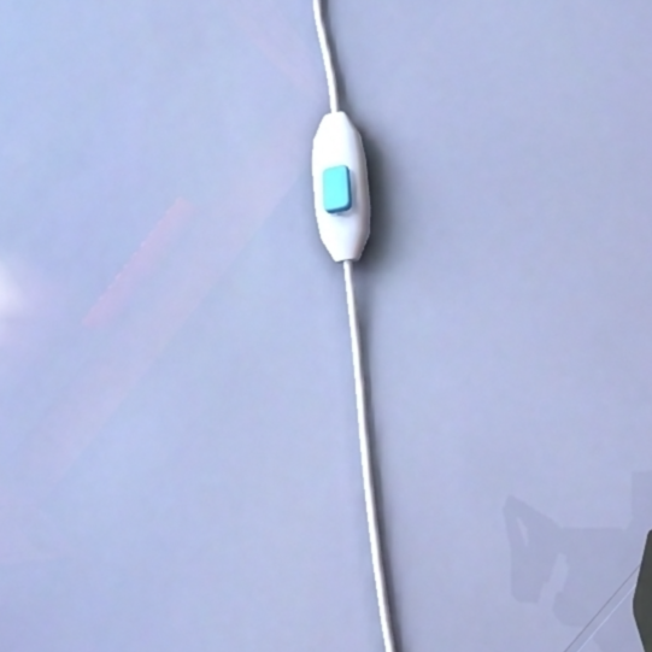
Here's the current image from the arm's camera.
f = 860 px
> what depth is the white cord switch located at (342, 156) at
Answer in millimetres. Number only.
391
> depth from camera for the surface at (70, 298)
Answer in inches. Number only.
17.6
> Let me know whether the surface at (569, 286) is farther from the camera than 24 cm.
Yes
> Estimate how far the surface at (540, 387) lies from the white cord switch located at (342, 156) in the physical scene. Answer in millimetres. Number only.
135
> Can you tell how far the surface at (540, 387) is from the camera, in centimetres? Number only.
35.8
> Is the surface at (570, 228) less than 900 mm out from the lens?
Yes
